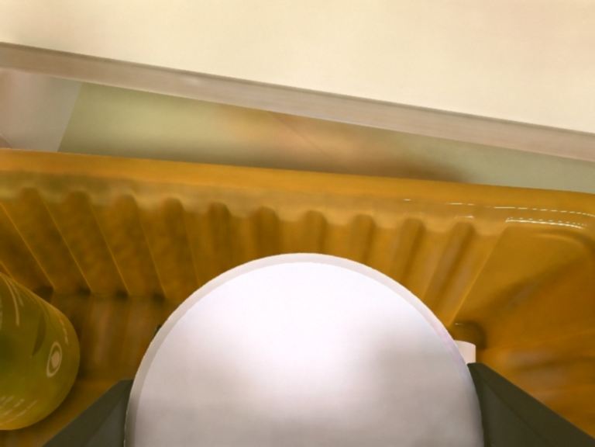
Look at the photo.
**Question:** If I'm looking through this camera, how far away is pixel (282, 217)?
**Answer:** 6.8 inches

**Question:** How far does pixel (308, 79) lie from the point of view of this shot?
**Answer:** 5.9 inches

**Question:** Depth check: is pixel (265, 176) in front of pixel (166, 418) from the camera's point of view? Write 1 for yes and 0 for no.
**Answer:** 0

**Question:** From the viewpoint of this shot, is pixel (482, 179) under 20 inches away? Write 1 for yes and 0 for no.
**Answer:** 1

